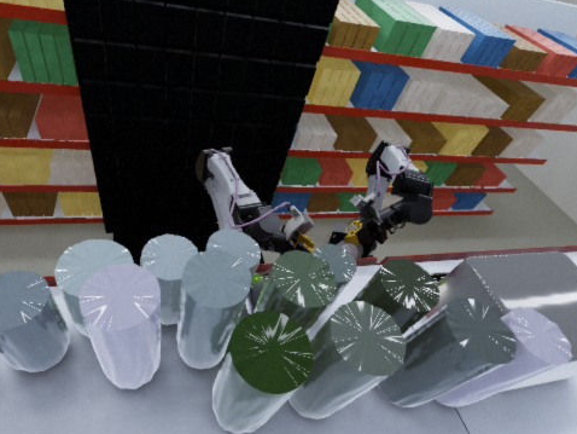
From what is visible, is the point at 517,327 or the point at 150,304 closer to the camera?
the point at 150,304

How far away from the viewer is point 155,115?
5.701ft

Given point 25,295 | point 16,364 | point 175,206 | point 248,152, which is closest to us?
point 25,295

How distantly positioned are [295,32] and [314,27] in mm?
98

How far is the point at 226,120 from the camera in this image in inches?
75.99

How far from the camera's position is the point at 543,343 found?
0.525m

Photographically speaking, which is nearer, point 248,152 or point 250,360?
point 250,360

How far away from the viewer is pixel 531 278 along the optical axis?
71.8 centimetres

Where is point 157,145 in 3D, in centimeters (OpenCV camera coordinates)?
(-76.7, -40.6, 190.7)

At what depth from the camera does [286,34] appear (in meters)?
1.665

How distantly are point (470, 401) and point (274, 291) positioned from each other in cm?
43.7

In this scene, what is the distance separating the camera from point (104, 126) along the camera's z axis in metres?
1.691

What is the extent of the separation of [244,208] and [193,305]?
47.6cm

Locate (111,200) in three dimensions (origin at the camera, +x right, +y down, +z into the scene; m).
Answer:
(-1.131, -0.104, 2.041)

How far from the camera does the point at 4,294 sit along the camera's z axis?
40.3 cm

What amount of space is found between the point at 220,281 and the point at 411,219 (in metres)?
0.594

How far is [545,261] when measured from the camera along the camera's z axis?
76.9 cm

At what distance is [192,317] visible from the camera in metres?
0.437

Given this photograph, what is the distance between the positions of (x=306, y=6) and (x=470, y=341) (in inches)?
62.31

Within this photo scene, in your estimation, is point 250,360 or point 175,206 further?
point 175,206

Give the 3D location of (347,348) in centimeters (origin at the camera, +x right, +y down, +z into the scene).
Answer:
(6.9, 16.4, 42.4)

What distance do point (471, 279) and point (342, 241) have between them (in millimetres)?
344

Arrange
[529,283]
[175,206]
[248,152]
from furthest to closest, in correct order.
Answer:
1. [175,206]
2. [248,152]
3. [529,283]
